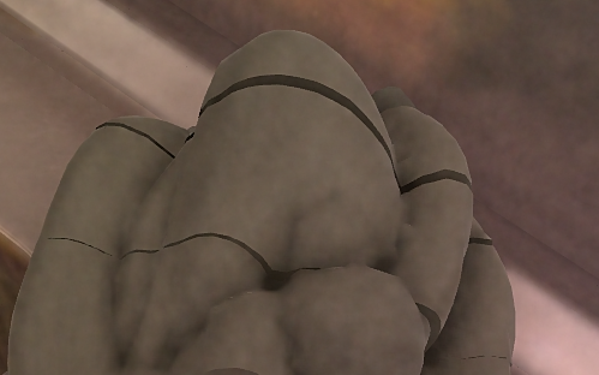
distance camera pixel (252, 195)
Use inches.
It's 5.3 in away.
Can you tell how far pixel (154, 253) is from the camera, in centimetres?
Roughly 13.3 cm.
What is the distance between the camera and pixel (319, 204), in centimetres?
Roughly 13.7 cm from the viewpoint.
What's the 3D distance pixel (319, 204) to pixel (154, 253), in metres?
Roughly 0.025 m in a straight line.
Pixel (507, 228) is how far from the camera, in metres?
Roughly 0.223 m.
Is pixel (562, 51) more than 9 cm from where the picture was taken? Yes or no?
Yes.
